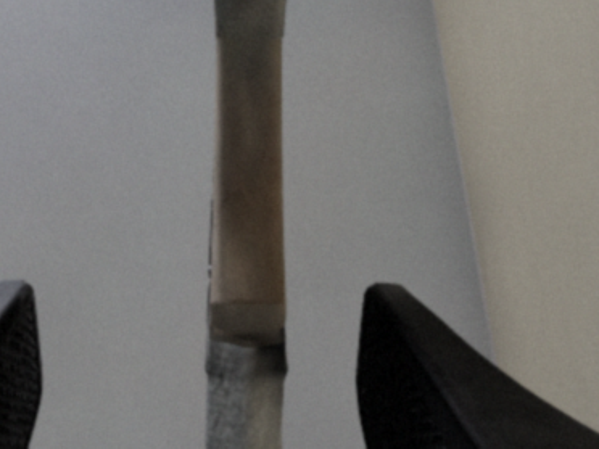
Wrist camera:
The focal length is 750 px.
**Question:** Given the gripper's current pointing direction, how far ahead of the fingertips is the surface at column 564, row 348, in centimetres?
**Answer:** ~23.3cm.

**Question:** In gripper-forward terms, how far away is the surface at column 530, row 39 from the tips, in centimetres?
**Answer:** ~35.4cm.

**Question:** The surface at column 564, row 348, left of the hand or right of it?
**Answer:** Right.

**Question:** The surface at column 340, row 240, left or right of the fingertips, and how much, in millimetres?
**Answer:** Right 104mm.

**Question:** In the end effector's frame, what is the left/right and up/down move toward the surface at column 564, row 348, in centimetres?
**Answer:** Right 20.0cm / down 17.4cm.

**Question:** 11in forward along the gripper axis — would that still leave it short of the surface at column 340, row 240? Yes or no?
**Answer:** Yes.

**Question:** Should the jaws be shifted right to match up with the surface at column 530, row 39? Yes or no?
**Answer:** Yes.

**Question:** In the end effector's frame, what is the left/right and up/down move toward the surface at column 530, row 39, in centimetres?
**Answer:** Right 20.4cm / down 3.1cm.

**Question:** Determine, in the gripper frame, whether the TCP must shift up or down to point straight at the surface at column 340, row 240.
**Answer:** Down.

